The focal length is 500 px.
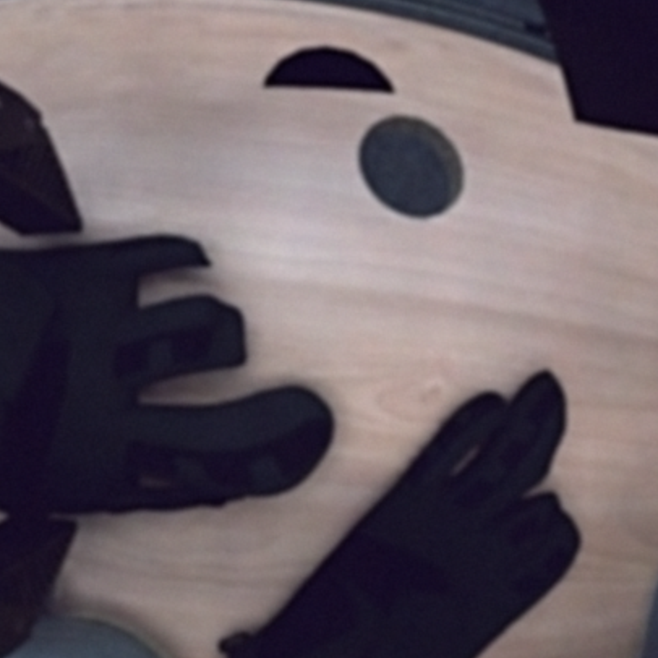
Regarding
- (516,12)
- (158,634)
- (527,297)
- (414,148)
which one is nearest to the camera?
(158,634)

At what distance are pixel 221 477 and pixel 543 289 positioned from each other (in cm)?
16.3

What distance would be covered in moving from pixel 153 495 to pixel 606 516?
0.215m

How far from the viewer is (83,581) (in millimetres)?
168

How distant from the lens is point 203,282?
0.620ft

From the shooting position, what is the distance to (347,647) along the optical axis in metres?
0.170

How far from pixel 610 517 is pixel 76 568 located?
0.825 ft

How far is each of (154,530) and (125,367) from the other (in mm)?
68

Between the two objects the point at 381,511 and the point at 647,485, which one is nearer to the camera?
the point at 381,511

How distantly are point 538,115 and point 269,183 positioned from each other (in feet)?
0.482

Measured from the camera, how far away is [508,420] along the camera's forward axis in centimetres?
19.3

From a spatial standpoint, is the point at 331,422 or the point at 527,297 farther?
the point at 527,297

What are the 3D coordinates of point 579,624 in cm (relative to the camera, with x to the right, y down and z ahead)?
(13.8, 15.1, 21.0)

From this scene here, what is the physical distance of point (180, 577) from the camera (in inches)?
6.94

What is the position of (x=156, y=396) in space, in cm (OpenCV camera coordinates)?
(-6.6, 2.6, 18.2)

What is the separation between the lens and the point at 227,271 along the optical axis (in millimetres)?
191

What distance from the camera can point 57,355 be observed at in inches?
6.28

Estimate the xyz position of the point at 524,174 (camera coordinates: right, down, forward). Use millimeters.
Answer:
(96, -74, 222)

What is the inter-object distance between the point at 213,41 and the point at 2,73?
104 millimetres

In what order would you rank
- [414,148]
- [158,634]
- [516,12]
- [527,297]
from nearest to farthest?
[158,634], [527,297], [414,148], [516,12]

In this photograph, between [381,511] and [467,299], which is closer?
[381,511]

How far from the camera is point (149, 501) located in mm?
159

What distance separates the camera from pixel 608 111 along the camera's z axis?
0.062 feet
